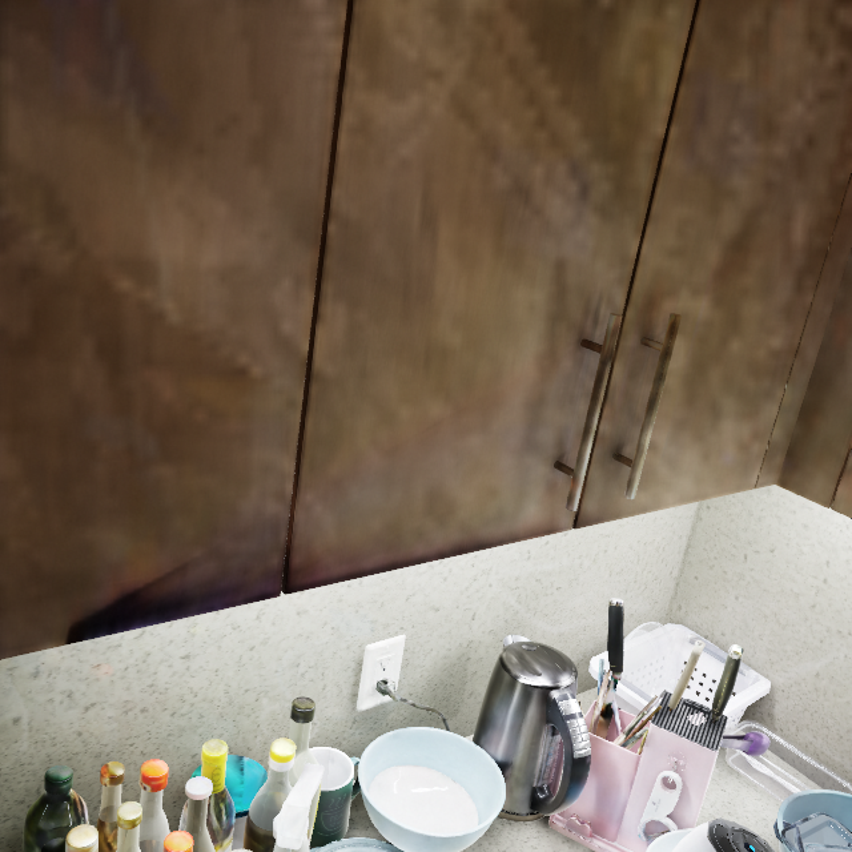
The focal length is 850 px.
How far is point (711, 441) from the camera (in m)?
1.054
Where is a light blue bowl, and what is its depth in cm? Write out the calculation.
Pixel: (486, 778)
Edge pixels: (361, 789), (505, 789)
Size in pixels = 505 − 361 = 144 px
Real size ≈ 21.4 cm
Distance = focal length × real size ÷ size in pixels = 850 × 21.4 ÷ 144 = 126.3 cm
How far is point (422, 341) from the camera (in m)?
0.720
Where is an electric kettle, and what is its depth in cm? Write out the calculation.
Pixel: (547, 740)
Edge pixels: (531, 641), (531, 813)
Size in pixels = 813 − 641 = 172 px
Real size ≈ 25.8 cm
Distance = focal length × real size ÷ size in pixels = 850 × 25.8 ÷ 172 = 127.5 cm
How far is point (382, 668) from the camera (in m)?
1.263
